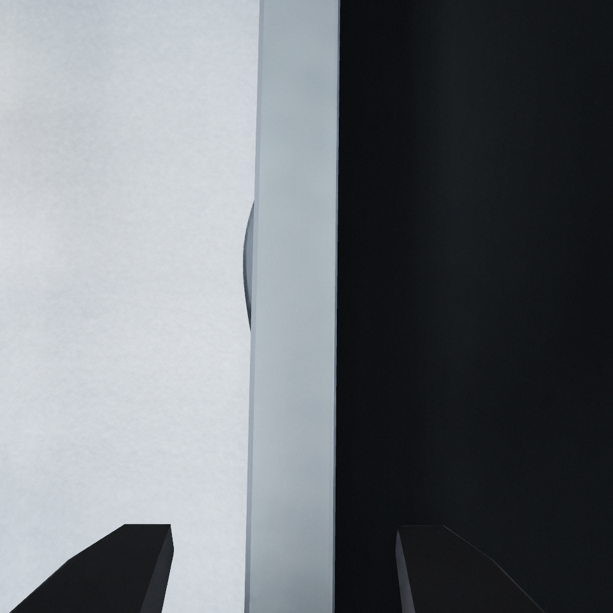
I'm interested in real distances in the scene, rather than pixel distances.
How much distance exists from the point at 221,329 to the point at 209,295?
0.013m

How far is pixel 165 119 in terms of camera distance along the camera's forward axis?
0.232 metres

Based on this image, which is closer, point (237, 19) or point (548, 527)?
point (548, 527)

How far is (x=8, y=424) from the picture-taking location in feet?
0.717

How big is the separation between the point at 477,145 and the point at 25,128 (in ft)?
0.549

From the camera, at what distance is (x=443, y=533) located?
0.391 ft

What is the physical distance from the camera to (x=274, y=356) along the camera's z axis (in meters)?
0.110

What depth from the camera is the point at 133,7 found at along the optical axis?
0.781 ft

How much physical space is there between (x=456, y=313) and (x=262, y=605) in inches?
5.66

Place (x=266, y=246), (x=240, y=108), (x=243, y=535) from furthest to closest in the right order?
(x=240, y=108)
(x=243, y=535)
(x=266, y=246)

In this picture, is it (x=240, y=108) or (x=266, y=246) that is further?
(x=240, y=108)

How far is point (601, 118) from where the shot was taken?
234mm

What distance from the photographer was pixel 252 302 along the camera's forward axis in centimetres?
11.3

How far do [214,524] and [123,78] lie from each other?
164mm

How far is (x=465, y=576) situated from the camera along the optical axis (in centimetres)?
10.8

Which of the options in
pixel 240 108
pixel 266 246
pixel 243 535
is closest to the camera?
pixel 266 246

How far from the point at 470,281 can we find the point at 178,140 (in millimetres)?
119

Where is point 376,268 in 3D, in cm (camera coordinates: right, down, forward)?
(2.6, -1.4, 22.8)

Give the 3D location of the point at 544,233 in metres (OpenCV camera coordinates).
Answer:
(0.087, -0.027, 0.229)

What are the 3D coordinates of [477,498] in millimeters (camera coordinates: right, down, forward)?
(60, 67, 217)

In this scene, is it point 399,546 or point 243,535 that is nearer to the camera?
point 399,546

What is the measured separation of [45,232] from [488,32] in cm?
18.2

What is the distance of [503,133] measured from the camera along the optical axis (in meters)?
0.234
